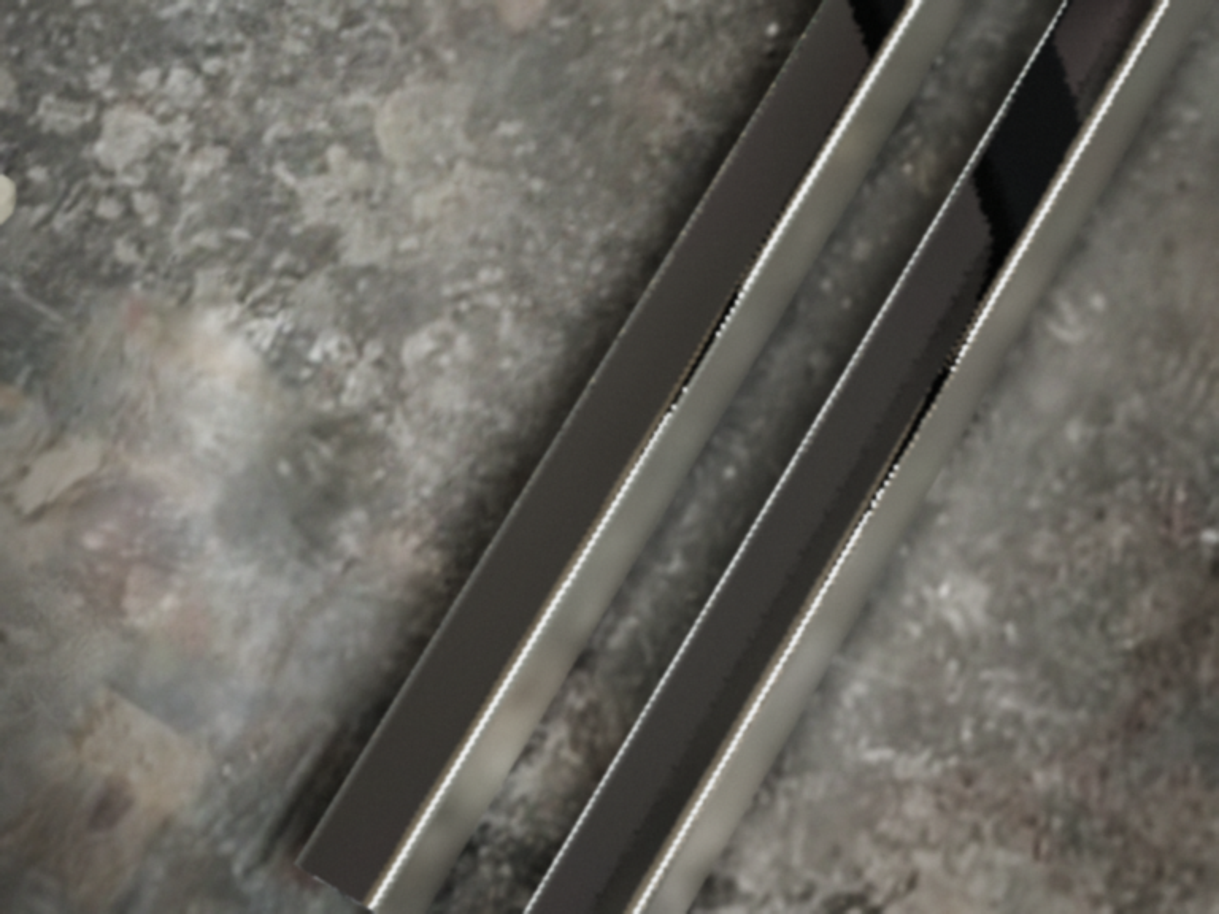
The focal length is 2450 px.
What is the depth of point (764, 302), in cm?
51.7
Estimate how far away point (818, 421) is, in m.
0.49
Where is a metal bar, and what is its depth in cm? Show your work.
Pixel: (799, 613)
Edge pixels: (812, 424), (928, 492)
Size in pixels = sqrt((928 - 812)**2 + (492 - 424)**2) = 134 px
Actual size ~ 2.8 cm
Distance from the camera = focal length * actual size / size in pixels = 2450 * 2.8 / 134 = 51.2 cm
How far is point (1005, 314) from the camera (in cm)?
49.5
